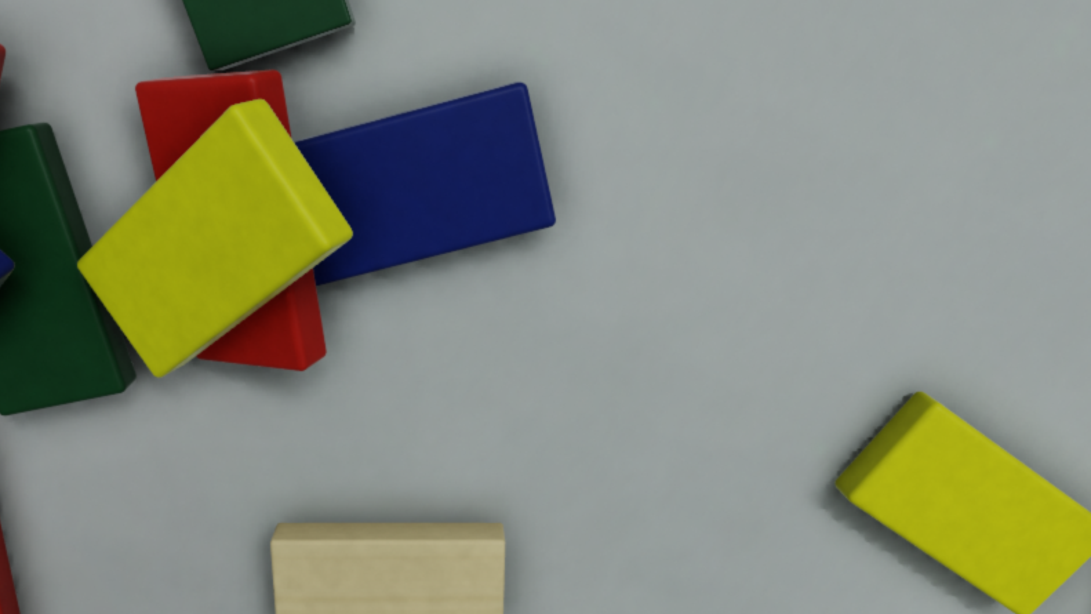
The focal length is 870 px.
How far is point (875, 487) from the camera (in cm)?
14.4
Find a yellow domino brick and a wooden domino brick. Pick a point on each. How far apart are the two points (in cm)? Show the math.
Yellow domino brick: at (215, 235), depth ≈ 11.6 cm
Wooden domino brick: at (399, 560), depth ≈ 14.8 cm
Difference across the image ≈ 5.5 cm
Depth difference = 14.8 - 11.6 = 3.2 cm
Total distance = √(difference across the image² + depth difference²) = √(5.5² + 3.2²) = 6.4 cm
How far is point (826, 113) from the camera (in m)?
0.133
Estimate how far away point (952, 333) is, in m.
0.144
